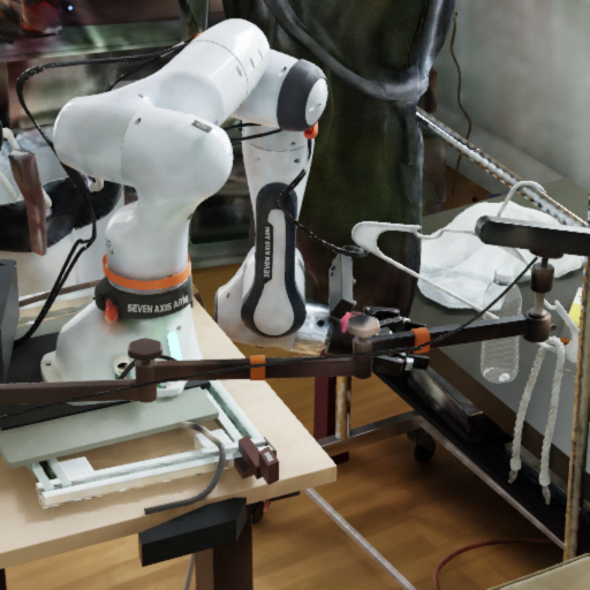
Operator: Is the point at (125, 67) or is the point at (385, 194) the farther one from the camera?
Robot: The point at (125, 67)
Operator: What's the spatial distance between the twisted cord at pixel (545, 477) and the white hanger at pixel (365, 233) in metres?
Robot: Roughly 0.48 m
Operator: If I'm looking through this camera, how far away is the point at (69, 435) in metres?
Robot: Roughly 3.07 m
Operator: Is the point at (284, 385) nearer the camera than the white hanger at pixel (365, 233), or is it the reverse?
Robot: The white hanger at pixel (365, 233)
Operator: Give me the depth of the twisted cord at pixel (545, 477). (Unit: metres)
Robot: Roughly 3.64 m
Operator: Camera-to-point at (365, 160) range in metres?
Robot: Roughly 3.76 m
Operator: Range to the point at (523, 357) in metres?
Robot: Roughly 3.84 m
